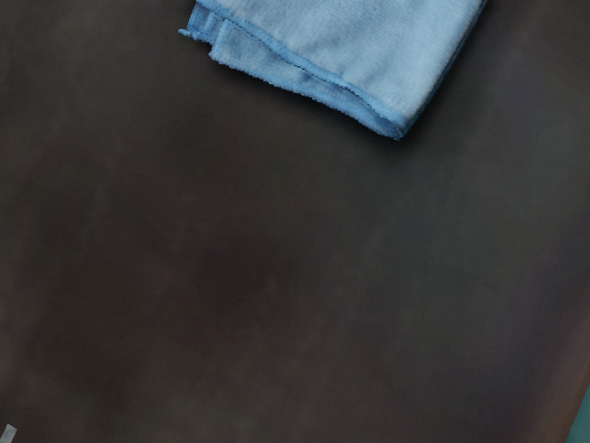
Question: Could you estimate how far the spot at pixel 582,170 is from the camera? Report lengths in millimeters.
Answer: 408 millimetres

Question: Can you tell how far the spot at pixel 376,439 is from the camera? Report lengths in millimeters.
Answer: 402 millimetres

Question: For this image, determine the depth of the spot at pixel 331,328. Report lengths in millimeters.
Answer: 410 millimetres

